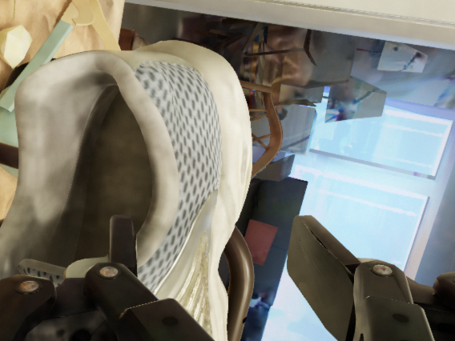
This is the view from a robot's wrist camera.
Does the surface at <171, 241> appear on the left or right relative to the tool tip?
left
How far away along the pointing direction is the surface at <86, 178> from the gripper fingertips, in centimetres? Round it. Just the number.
8
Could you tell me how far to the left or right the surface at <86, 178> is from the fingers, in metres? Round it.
left 0.05
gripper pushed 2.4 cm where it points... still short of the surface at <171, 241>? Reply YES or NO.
NO
